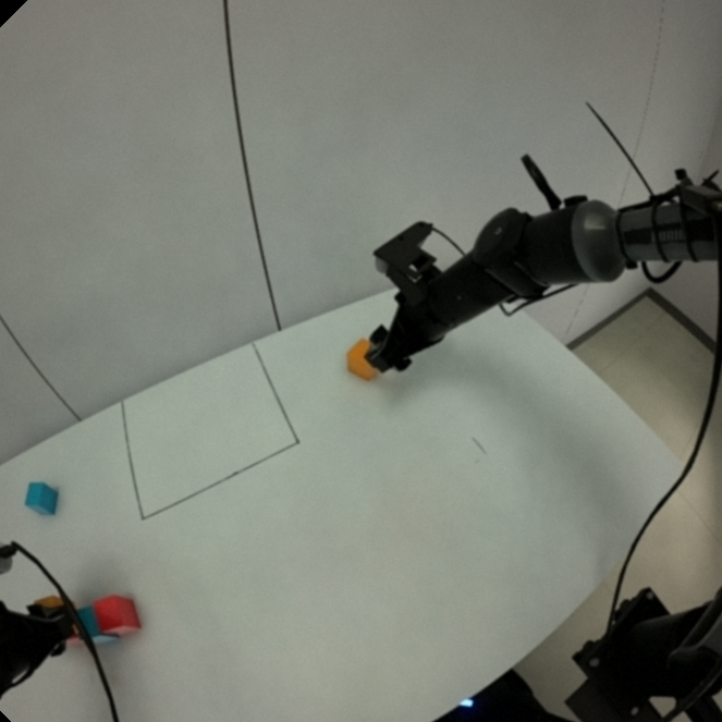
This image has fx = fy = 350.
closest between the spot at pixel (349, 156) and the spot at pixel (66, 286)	the spot at pixel (66, 286)
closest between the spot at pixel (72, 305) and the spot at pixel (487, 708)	the spot at pixel (72, 305)
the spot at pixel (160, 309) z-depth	45 cm
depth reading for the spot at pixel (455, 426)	46 cm
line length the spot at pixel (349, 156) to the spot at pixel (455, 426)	41 cm
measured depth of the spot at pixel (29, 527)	33 cm
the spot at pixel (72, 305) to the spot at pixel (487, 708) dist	117 cm
